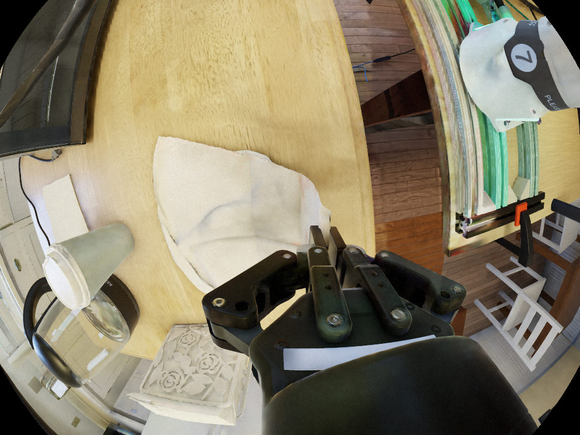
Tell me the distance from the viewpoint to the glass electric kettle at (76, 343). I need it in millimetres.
~182 mm
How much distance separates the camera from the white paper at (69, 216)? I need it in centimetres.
~28.7 cm
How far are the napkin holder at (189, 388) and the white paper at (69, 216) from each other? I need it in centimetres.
~38.4 cm
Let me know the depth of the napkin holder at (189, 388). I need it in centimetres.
~21.5 cm
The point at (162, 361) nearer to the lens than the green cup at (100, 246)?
no
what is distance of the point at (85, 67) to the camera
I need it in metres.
~0.177 m
